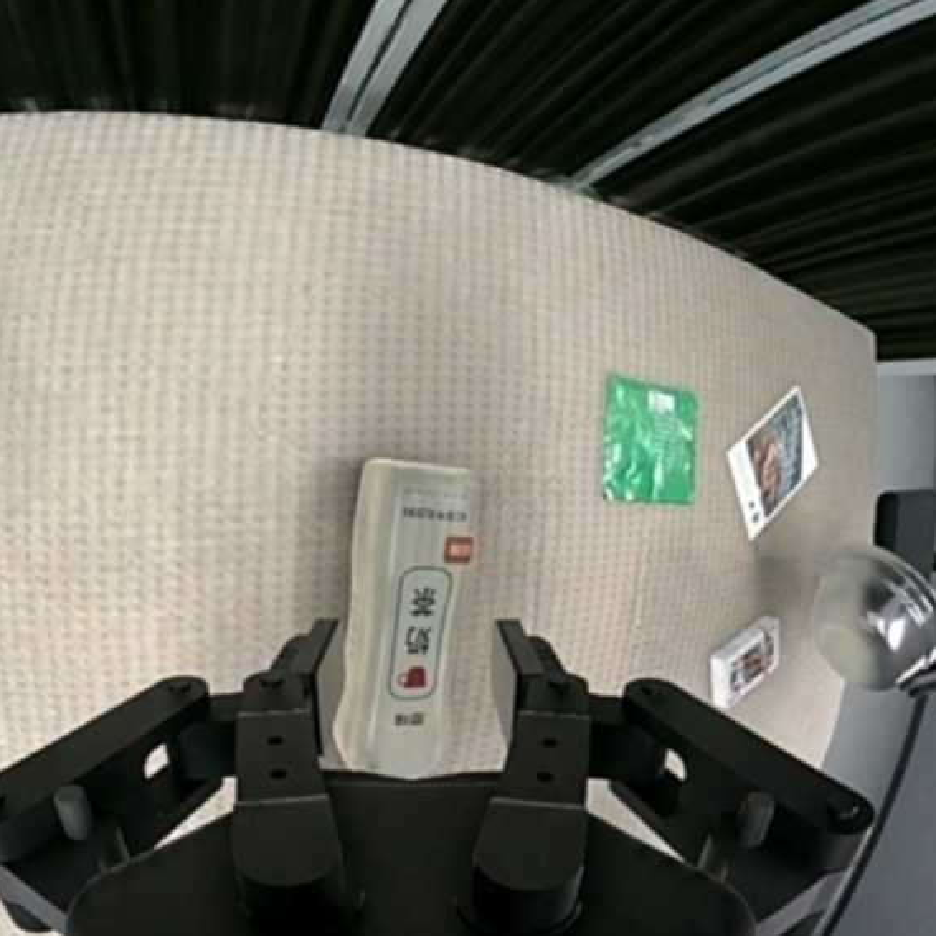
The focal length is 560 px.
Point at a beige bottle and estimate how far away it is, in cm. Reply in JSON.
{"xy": [375, 710], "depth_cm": 27.2}
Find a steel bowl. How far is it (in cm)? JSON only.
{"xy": [867, 591], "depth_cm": 27.9}
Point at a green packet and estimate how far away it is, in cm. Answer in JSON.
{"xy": [654, 439], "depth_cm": 38.7}
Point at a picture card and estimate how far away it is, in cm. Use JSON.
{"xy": [788, 449], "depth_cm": 46.1}
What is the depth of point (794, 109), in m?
0.635
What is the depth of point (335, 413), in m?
0.313
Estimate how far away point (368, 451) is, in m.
0.321
